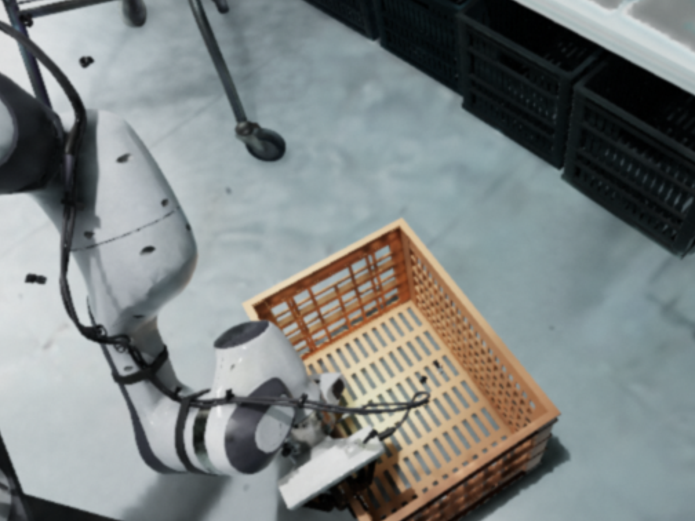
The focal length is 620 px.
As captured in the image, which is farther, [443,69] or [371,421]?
[443,69]

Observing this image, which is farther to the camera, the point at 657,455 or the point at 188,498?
the point at 188,498

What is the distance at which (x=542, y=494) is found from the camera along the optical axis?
3.625ft

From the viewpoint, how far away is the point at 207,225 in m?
1.61

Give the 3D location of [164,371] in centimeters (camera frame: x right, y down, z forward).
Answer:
(-20.8, 13.1, 75.1)

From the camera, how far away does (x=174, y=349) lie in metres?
1.45

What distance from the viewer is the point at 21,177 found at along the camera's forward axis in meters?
0.52

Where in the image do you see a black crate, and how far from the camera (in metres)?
[603,135], 1.247 metres

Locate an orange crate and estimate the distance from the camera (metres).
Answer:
[470, 496], 1.033 metres

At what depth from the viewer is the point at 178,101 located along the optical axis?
1.88 meters

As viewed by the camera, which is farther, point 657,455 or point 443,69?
point 443,69

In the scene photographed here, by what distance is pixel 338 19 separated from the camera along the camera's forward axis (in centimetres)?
191.4

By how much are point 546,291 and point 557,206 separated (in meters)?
0.23

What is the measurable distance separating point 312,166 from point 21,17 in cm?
111.4

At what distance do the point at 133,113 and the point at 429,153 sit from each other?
0.87m

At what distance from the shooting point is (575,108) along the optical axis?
1259 millimetres

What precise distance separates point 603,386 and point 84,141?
101.4cm

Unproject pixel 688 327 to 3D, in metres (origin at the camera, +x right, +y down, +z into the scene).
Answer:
(0.706, 0.137, 1.204)

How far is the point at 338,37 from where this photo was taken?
1882 millimetres
